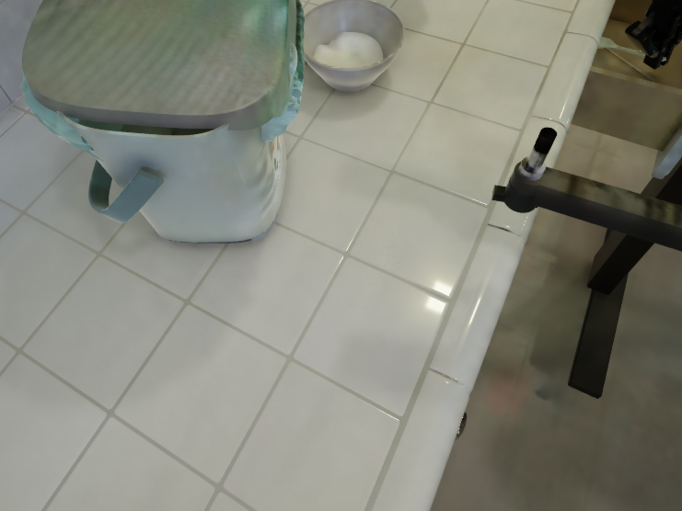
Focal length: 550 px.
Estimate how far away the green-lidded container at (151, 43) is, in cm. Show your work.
True size ≈ 19.5 cm
Opposite edges: (22, 59), (300, 99)
Size in pixels = sqrt((300 - 22)^2 + (99 - 59)^2) = 281 px
Distance from the camera = focal length * true size / size in pixels = 550 * 19.5 / 281 = 38.2 cm
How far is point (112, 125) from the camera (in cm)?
40.2
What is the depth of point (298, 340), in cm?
48.3
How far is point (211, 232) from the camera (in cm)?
51.8
